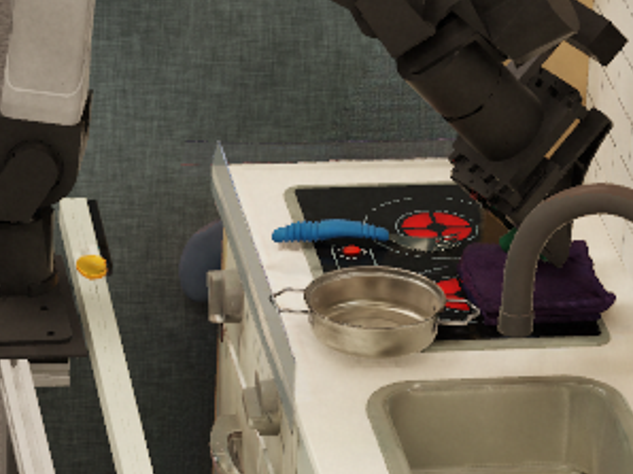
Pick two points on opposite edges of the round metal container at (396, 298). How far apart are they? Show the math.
True span ≈ 13.2 cm
Edges: (293, 312), (480, 312)
Span in pixels = 480 − 293 = 187 px
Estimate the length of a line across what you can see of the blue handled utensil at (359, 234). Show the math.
True span ≈ 13.5 cm
Edges: (276, 229), (458, 240)
Span in pixels = √((458 − 276)² + (240 − 229)²) = 182 px
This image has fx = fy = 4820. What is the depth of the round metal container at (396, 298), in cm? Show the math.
Depth = focal length × true span / span in pixels = 4820 × 13.2 / 187 = 340.2 cm
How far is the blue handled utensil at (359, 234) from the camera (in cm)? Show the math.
Depth = focal length × true span / span in pixels = 4820 × 13.5 / 182 = 357.5 cm
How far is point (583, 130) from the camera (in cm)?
340.3
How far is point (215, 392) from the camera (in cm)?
372.9
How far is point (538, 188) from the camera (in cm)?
338.7
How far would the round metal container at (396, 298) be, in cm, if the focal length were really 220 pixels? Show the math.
Depth = focal length × true span / span in pixels = 220 × 13.2 / 187 = 15.5 cm
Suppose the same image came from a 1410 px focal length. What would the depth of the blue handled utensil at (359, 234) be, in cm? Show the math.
Depth = focal length × true span / span in pixels = 1410 × 13.5 / 182 = 104.6 cm
